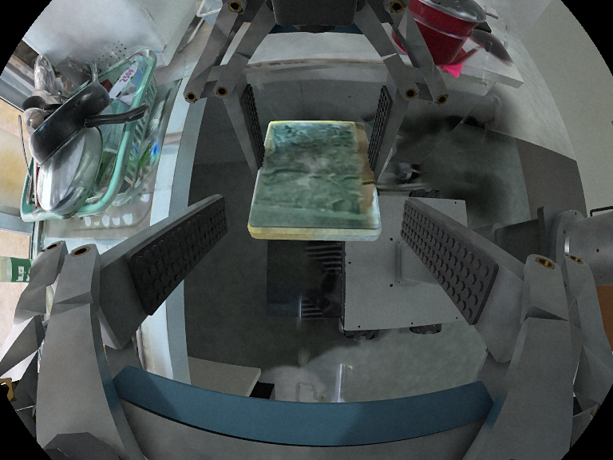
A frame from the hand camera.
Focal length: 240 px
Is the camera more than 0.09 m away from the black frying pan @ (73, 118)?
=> yep
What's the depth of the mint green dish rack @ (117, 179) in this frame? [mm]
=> Somewhere near 279 mm.
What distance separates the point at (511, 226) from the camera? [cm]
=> That's 31.5 cm.
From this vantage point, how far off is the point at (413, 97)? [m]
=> Roughly 0.099 m.
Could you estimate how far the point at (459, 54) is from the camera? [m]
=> That's 0.382 m.
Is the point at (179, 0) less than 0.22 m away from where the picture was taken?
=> nope
